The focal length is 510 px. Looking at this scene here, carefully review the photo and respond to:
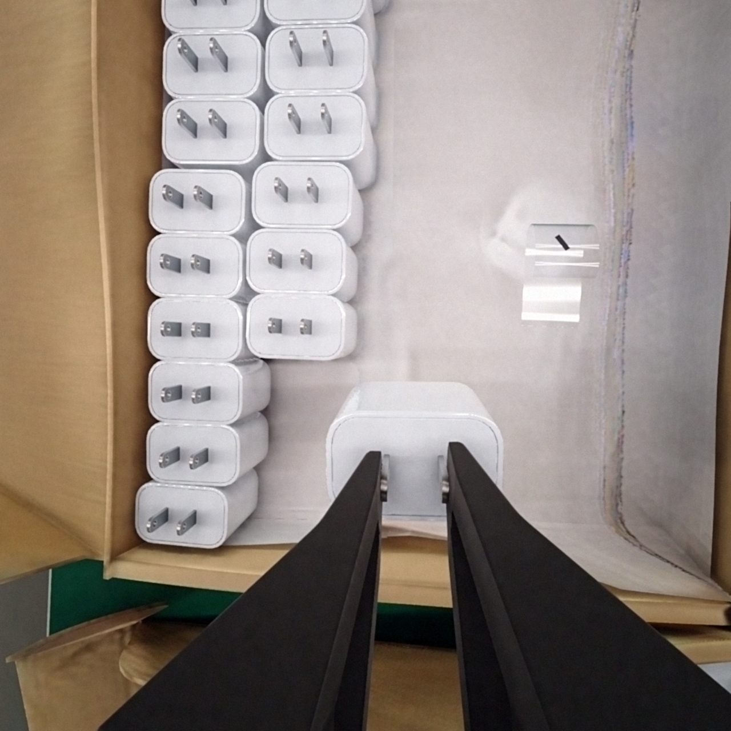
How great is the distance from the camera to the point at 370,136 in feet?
0.744

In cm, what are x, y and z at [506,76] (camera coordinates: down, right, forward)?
(-13.6, 6.6, 24.1)

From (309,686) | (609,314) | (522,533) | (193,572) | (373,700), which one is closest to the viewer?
(309,686)

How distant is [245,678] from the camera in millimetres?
51

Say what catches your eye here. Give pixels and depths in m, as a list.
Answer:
- white charger plug (292,268): 0.212 m

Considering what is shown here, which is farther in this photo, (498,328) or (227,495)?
(498,328)

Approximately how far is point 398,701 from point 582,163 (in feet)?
0.787

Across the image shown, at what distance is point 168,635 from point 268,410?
120mm

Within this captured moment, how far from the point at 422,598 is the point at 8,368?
0.240 meters

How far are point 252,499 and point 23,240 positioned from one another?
167 mm

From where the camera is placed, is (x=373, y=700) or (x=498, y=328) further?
(x=498, y=328)

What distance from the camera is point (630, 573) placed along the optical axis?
20.6 cm

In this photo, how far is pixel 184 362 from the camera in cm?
21.9

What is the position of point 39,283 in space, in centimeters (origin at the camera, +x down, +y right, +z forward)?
(-3.8, -15.1, 23.8)

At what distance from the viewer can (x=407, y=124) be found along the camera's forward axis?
24.7cm

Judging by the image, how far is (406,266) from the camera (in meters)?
0.250

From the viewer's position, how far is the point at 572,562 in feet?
0.213

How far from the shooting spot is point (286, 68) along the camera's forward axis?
8.19 inches
